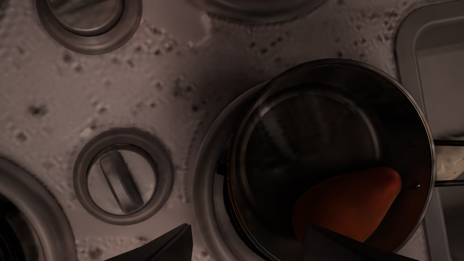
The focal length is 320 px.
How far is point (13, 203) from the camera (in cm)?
16.1
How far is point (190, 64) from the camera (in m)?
0.18
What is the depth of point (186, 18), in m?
0.18
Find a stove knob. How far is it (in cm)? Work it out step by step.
Position in the image: (132, 177)
Opposite edges: (87, 192), (157, 169)
Apparent span = √((157 − 87)² + (192 − 169)²) = 74 px
True span ≈ 3.7 cm
Depth = focal length × true span ÷ apparent span = 320 × 3.7 ÷ 74 = 16.0 cm
